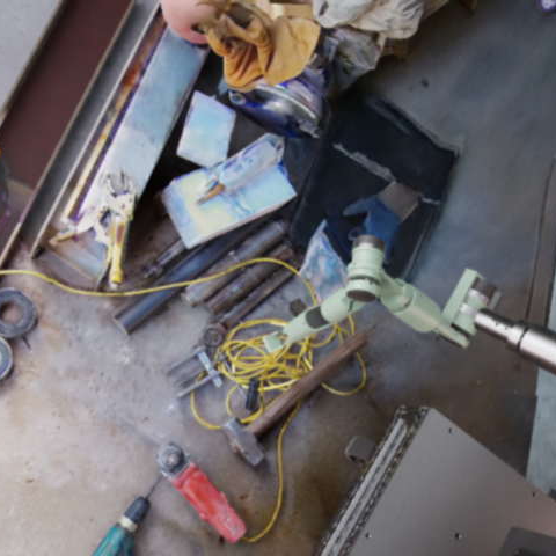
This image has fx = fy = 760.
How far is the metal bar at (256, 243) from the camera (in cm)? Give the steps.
Physical span ≈ 20.3 cm
Endpoints: (219, 273), (287, 219)
Span in pixels = √((287 − 219)² + (273 − 219)²) = 87 px
Depth = focal length × physical span / span in pixels = 760 × 20.3 / 87 = 177.3 cm
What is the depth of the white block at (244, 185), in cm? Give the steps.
Physical span ≈ 26.5 cm
Endpoints: (171, 218), (285, 167)
Span in pixels = √((285 − 171)² + (218 − 167)²) = 125 px
Depth = focal length × physical span / span in pixels = 760 × 26.5 / 125 = 161.1 cm
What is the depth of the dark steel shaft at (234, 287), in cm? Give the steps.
Physical span ≈ 17.9 cm
Endpoints: (206, 310), (269, 260)
Span in pixels = √((269 − 206)² + (310 − 260)²) = 80 px
Depth = focal length × physical span / span in pixels = 760 × 17.9 / 80 = 170.0 cm
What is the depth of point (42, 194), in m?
1.583
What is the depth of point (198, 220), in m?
1.523
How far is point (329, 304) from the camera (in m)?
1.332
